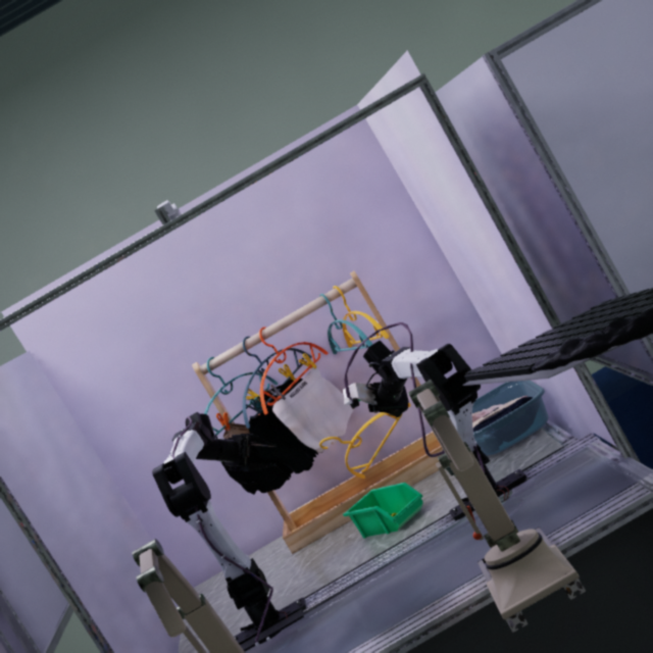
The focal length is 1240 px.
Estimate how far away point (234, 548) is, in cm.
295.3
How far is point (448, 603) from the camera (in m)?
2.483
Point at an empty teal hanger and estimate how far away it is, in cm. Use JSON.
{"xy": [360, 332], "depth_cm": 337.2}
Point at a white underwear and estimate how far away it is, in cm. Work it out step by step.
Position in the image: (318, 416)
Endpoints: (292, 388), (340, 436)
Apparent span = √((340 − 292)² + (436 − 388)²) = 68 px
Actual span ≈ 20.3 cm
Distance from the camera = focal length × actual span / apparent span = 1240 × 20.3 / 68 = 370.2 cm
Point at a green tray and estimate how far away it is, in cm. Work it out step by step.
Position in the image: (365, 520)
Endpoints: (360, 531), (411, 486)
Apparent span = √((411 − 360)² + (531 − 486)²) = 68 px
Actual span ≈ 18.2 cm
Distance from the camera = focal length × actual span / apparent span = 1240 × 18.2 / 68 = 331.9 cm
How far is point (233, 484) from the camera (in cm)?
372.4
